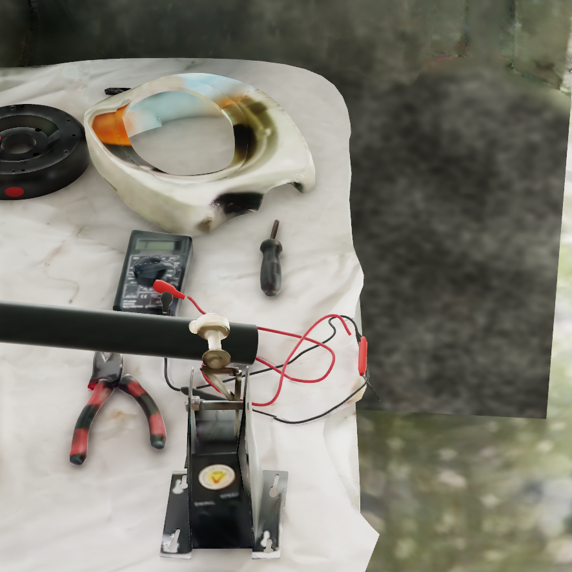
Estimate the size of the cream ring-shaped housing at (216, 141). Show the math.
Real span ~ 23.1 cm
Edges: (111, 185), (286, 112)
Span in the image = sqrt((286 - 111)**2 + (185 - 112)**2) = 190 px
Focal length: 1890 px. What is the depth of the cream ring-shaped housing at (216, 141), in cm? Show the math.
Depth = focal length * real span / span in the image = 1890 * 23.1 / 190 = 229.8 cm
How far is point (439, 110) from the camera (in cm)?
255.0
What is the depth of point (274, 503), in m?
1.771
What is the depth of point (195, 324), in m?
1.685
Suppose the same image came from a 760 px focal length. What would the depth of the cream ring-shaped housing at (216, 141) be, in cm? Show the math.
Depth = focal length * real span / span in the image = 760 * 23.1 / 190 = 92.4 cm
